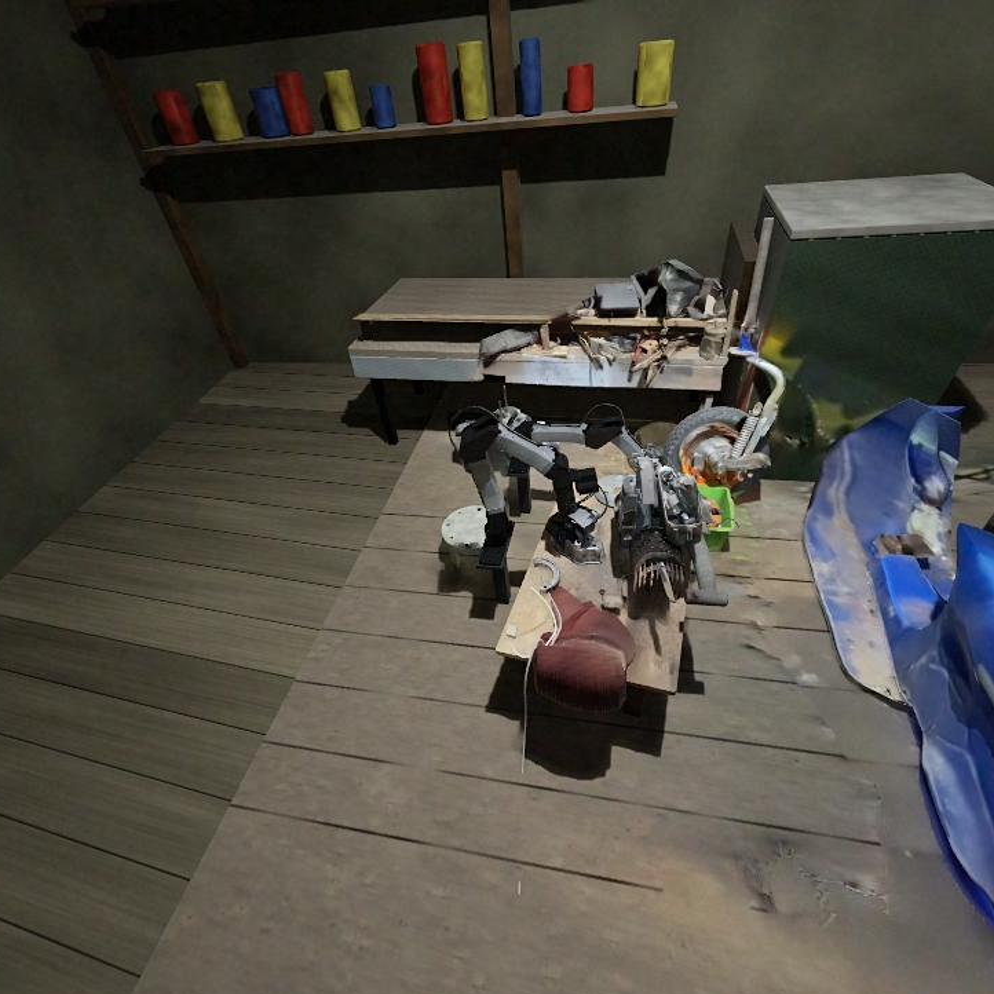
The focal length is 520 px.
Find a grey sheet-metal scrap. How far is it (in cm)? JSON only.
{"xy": [669, 284], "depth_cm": 182.8}
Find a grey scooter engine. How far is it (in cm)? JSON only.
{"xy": [651, 538], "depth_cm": 131.5}
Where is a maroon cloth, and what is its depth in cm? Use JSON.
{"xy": [605, 640], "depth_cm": 131.1}
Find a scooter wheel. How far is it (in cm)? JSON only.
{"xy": [731, 464], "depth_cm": 188.4}
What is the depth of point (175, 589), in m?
2.04
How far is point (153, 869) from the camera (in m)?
1.35
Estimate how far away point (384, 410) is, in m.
2.46
